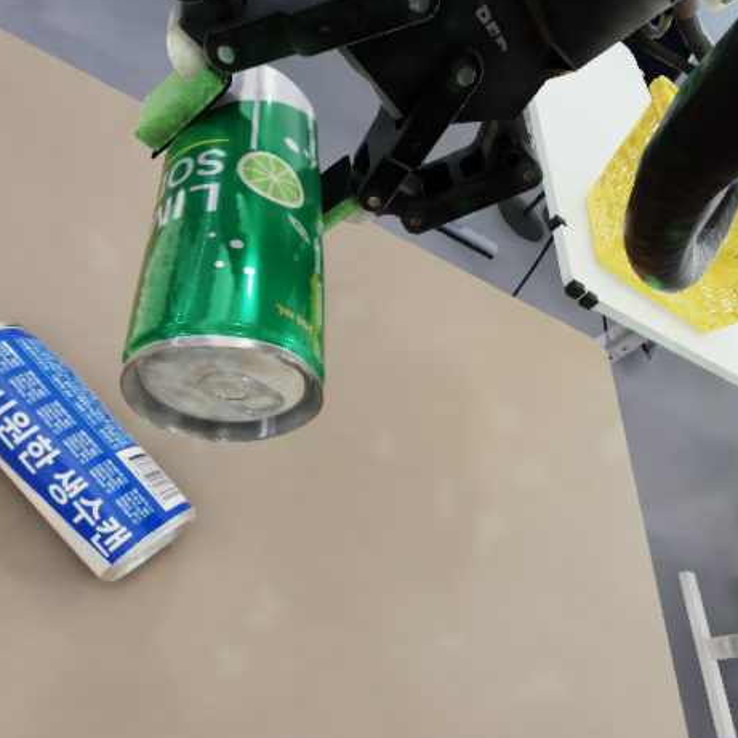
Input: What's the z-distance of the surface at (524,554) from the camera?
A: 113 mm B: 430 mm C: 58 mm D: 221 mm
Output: B
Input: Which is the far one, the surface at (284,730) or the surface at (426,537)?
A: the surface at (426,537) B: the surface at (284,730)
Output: A
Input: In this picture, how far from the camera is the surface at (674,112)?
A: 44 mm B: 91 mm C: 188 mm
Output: B
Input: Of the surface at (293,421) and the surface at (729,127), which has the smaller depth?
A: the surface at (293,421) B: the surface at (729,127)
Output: B
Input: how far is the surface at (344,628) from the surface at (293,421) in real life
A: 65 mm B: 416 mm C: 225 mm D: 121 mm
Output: C
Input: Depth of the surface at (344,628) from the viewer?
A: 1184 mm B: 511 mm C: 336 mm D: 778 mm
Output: C
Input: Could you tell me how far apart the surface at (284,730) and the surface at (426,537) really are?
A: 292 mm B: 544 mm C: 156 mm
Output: C
